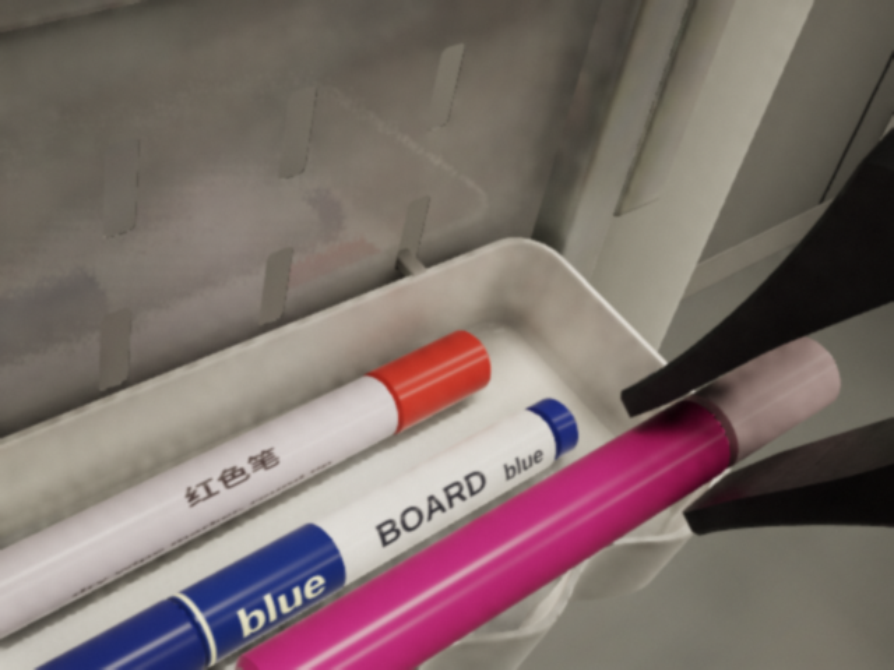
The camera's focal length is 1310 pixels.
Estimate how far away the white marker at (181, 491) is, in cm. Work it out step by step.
True size ~ 1.5 cm
Edges: (170, 469), (203, 532)
Apparent size = sqrt((203 - 170)**2 + (532 - 469)**2) = 71 px
Depth = focal length * true size / apparent size = 1310 * 1.5 / 71 = 27.7 cm
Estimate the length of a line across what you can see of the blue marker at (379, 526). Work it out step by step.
True size ~ 1.5 cm
Edges: (362, 494), (395, 555)
Apparent size = sqrt((395 - 362)**2 + (555 - 494)**2) = 69 px
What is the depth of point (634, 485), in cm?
22.1
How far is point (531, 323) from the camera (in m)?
0.343
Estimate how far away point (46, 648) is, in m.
0.255
